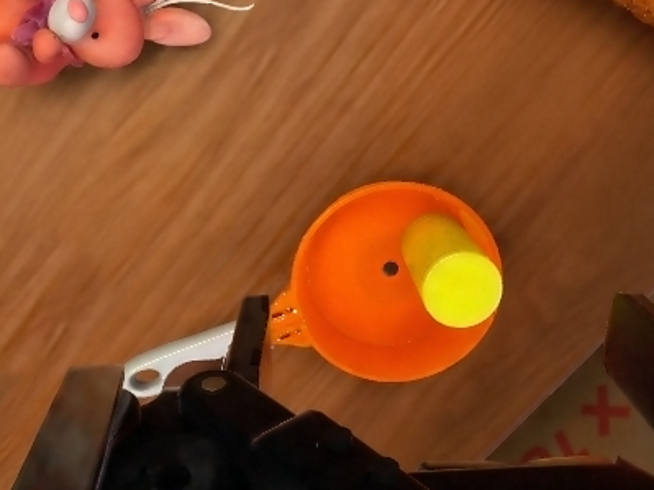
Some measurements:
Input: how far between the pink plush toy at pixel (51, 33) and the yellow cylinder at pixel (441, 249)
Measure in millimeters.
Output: 160 mm
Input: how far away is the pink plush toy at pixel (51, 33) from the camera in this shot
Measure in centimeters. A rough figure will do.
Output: 23 cm
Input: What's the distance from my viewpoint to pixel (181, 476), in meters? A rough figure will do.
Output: 0.10 m
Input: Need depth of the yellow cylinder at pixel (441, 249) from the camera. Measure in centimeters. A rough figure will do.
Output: 23 cm
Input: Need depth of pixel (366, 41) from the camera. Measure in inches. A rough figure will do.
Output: 10 in
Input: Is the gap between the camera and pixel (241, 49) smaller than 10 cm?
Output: No
